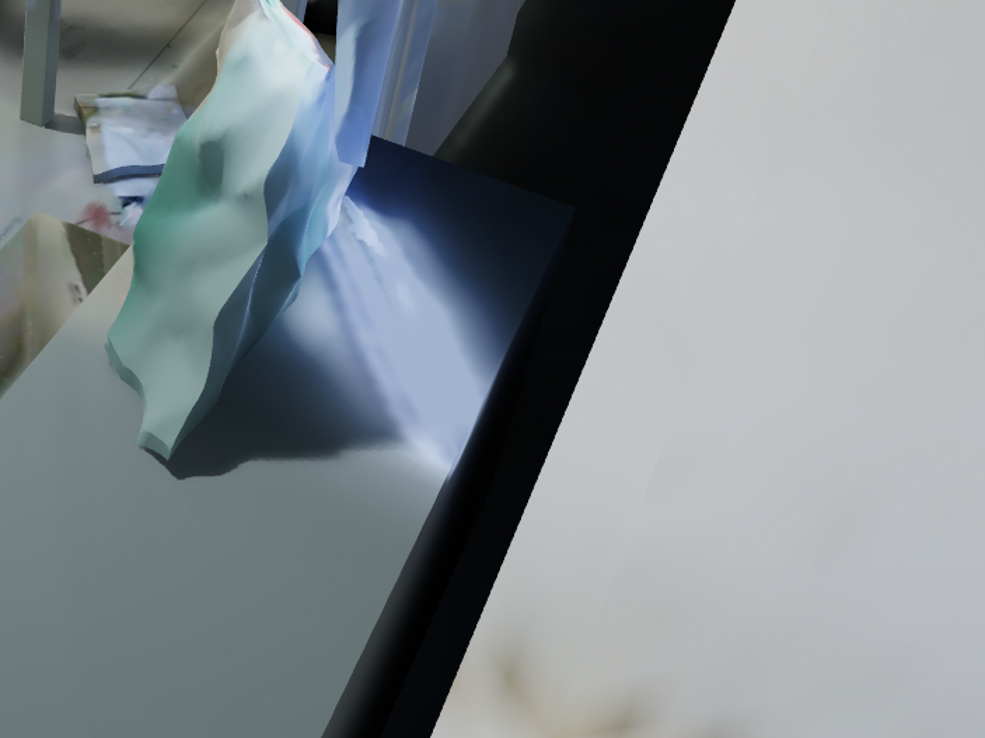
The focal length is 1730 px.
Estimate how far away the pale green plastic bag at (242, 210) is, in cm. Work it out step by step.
Physical size ≈ 39.6 cm
Edge pixels: (142, 445), (316, 37)
Apparent size = sqrt((316 - 142)^2 + (445 - 37)^2) = 444 px
Depth = focal length * physical size / apparent size = 1730 * 39.6 / 444 = 154.3 cm
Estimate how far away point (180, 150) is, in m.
1.591
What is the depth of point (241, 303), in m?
1.534
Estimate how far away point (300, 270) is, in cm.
171.6
